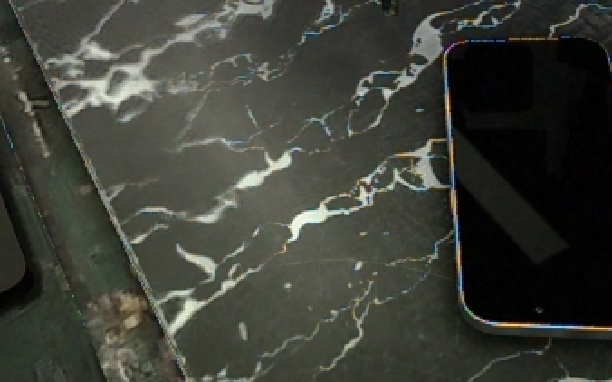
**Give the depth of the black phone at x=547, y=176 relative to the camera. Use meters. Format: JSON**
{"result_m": 0.351}

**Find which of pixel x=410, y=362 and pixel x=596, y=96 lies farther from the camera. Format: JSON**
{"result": "pixel x=596, y=96"}

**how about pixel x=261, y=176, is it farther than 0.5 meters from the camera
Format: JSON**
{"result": false}

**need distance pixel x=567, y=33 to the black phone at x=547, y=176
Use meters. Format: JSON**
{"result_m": 0.093}

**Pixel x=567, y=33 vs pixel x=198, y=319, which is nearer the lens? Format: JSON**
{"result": "pixel x=198, y=319"}

